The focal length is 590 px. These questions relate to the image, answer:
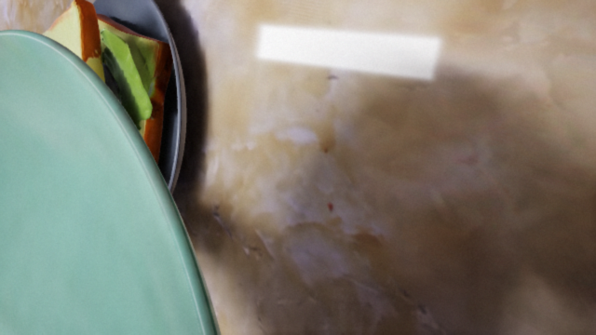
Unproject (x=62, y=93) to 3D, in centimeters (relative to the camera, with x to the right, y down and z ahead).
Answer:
(-5.0, -1.6, 12.5)

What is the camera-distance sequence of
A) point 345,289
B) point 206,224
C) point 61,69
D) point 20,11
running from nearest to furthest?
1. point 61,69
2. point 345,289
3. point 206,224
4. point 20,11

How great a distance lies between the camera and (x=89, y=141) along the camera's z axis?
0.13 metres

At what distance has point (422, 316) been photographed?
0.746 feet

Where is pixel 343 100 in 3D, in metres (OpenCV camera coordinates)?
(0.020, -0.030, 0.260)

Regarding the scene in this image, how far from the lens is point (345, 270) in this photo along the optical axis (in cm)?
25.8

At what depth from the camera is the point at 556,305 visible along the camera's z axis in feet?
0.62

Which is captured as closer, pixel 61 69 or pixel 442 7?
pixel 61 69

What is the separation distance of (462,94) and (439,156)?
25 mm

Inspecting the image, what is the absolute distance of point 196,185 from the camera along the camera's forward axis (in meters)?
0.35

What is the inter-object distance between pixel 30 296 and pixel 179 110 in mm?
176

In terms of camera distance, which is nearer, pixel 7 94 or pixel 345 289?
pixel 7 94

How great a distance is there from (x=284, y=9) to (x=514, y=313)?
17.5 centimetres

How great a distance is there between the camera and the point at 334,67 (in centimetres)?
26.4

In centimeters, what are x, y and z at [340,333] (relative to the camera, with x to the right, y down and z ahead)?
(1.9, 7.3, 26.0)

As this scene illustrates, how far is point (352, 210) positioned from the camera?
0.26 m

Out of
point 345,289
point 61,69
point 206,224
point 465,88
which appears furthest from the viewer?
point 206,224

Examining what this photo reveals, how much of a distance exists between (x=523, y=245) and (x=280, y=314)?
13.4cm

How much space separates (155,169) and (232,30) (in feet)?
0.81

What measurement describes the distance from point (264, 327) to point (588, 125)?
7.28 inches

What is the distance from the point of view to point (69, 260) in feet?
0.47

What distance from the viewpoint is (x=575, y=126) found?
18.5 centimetres
